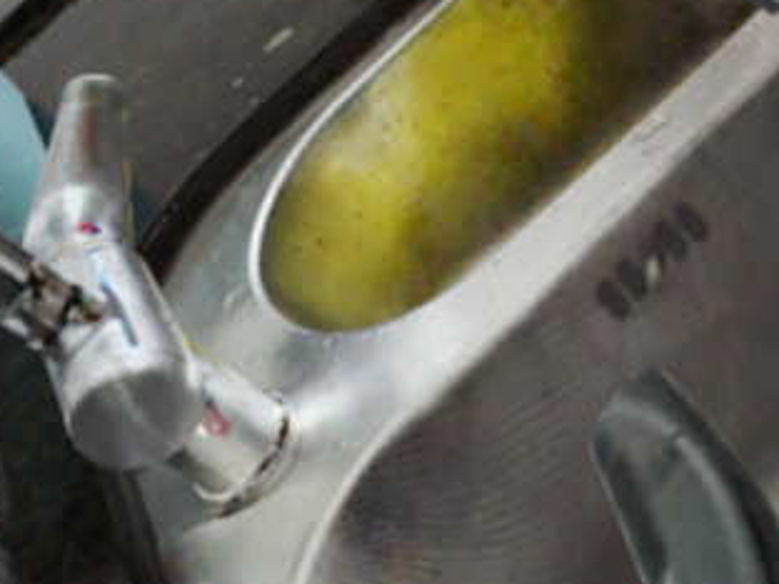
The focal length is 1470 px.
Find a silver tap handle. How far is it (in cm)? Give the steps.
Location: (78, 213)
Edge pixels: (77, 77), (77, 244)
Span in pixels = 244 − 77 = 167 px
Real span ≈ 6.7 cm
Depth = focal length × real span / span in pixels = 1470 × 6.7 / 167 = 59.0 cm
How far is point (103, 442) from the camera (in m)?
0.521
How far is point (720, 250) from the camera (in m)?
0.575
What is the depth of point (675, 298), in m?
0.576
